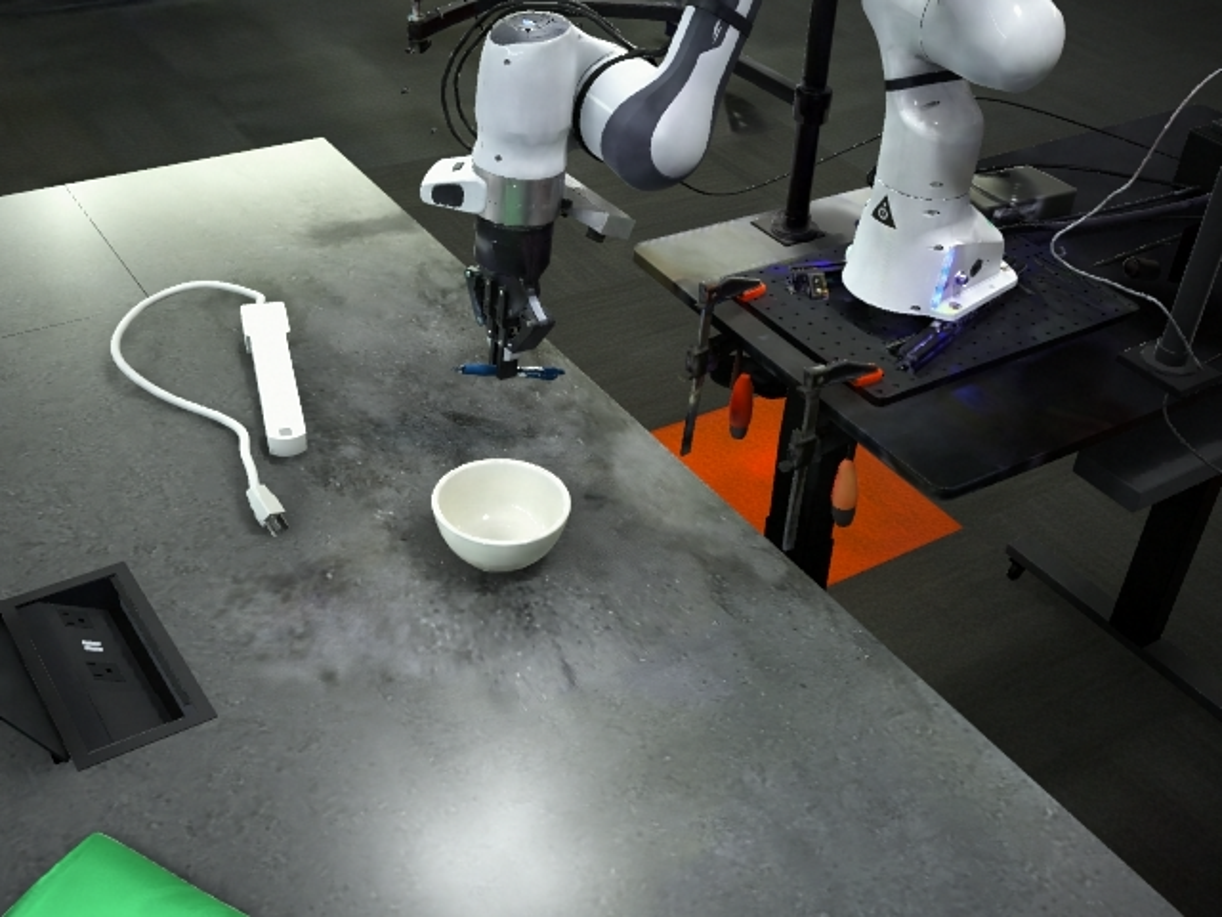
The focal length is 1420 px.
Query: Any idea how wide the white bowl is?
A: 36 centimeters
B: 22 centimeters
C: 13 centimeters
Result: C
